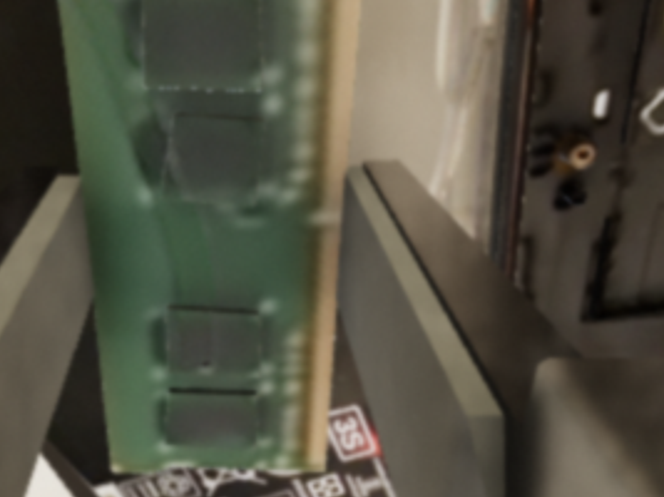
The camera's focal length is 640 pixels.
Tell me by how much the spot at pixel x=545, y=309 is farther from the camera than the spot at pixel x=118, y=416.

Roughly 6.5 centimeters.

Tell me by how much the spot at pixel x=558, y=264 is farther from the camera than the green ram stick at pixel x=227, y=195.

Roughly 7.2 centimeters.

Tell me by how much the spot at pixel x=610, y=222 is farther from the camera than the spot at pixel x=175, y=413.

Roughly 5.5 centimeters.

what is distance of the spot at pixel x=130, y=465 to the camera

Roughly 8.5 centimeters from the viewpoint.

From the camera, how far is the spot at pixel x=309, y=80?

6.6 centimeters, roughly.

